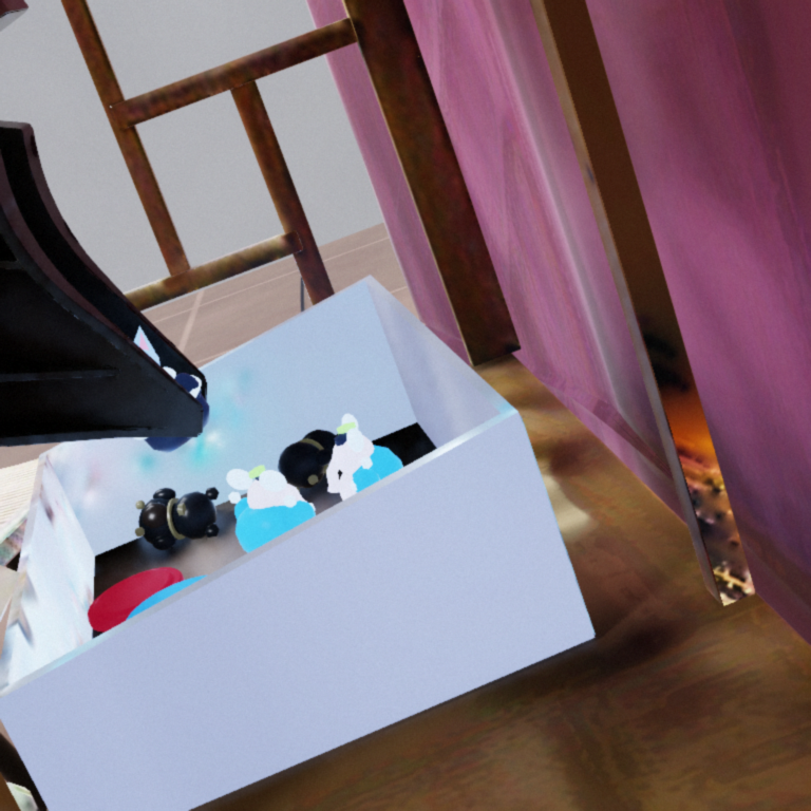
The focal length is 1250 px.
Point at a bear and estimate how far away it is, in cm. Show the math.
Location: (187, 516)
Edge pixels: (139, 519), (216, 517)
Size in the image = √((216 - 139)² + (519 - 517)²) = 77 px
True size ≈ 3.7 cm
Distance = focal length · true size / size in the image = 1250 · 3.7 / 77 = 60.1 cm
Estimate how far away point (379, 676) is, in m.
0.400
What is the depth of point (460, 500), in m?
0.389
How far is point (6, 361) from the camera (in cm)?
42.7
